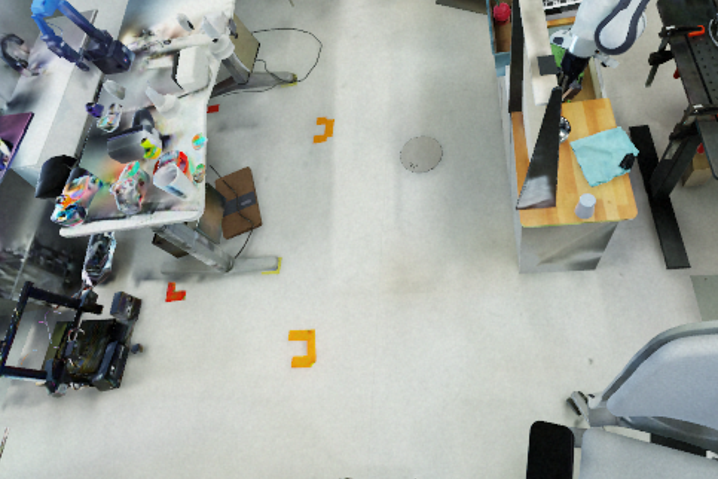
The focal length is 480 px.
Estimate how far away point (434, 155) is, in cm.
214.6
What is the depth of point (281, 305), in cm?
200.6
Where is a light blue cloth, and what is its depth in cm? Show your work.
Pixel: (601, 150)
Endpoints: (580, 165), (632, 142)
Size in the image = √((632 − 580)² + (165 − 142)²) = 57 px
Actual size ≈ 16.2 cm
Depth = focal length × actual size ÷ size in the image = 480 × 16.2 ÷ 57 = 136.4 cm
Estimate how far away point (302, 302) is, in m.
1.989
